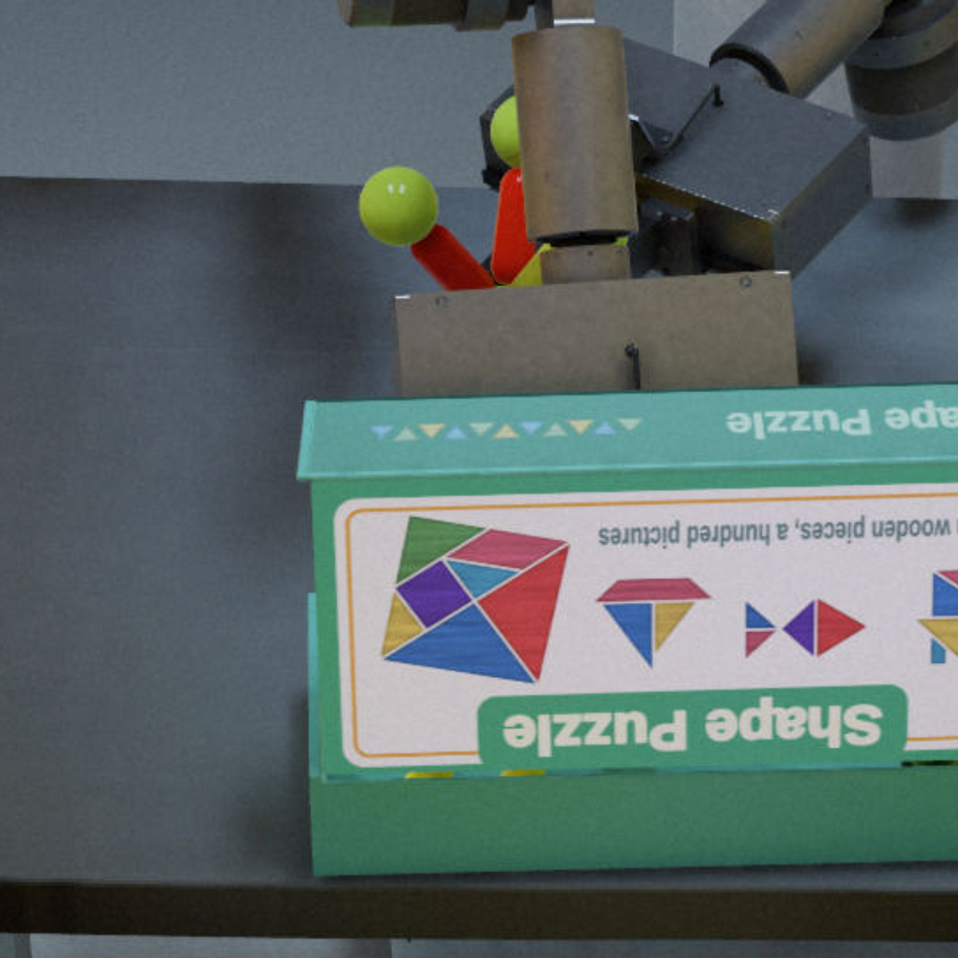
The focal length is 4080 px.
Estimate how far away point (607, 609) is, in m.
1.61
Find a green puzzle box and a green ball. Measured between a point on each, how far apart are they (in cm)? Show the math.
Green puzzle box: pixel (724, 708), depth ≈ 163.6 cm
Green ball: pixel (389, 202), depth ≈ 176.1 cm
Difference in the image plane ≈ 26.8 cm
Depth difference = 176.1 - 163.6 = 12.5 cm
Distance = √(difference in the image plane² + depth difference²) = √(26.8² + 12.5²) = 29.6 cm
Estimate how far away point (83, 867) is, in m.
1.67
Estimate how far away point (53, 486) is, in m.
1.88
